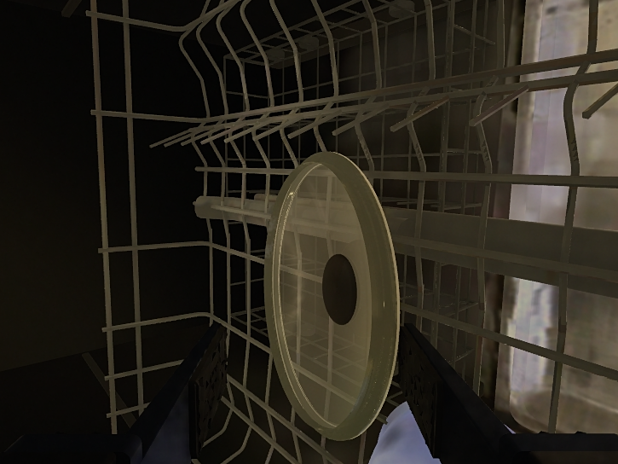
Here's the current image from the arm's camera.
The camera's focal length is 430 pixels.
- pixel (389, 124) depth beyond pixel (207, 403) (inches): 21.3
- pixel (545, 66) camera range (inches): 6.9
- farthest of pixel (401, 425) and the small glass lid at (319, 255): small glass lid at (319, 255)
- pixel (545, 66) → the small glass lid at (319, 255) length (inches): 6.1
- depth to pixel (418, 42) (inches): 24.9
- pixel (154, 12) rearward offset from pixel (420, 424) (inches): 19.6
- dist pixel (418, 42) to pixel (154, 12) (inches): 15.7
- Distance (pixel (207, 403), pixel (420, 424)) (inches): 2.8
